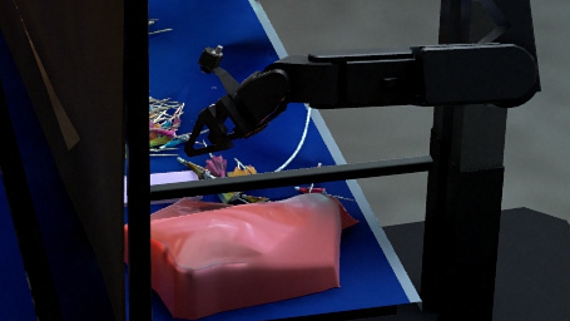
Looking at this photo, is point x=214, y=44 farther from the camera than the large dark brown panel seen at x=72, y=68?
A: Yes
B: No
A
What distance separates point x=381, y=50 from the camera?
A: 3.5 m
B: 1.6 m
A
Please tell me the depth of the red plastic bag seen at x=208, y=248 as seen from the camera.
A: 2.1 m
B: 3.4 m
B
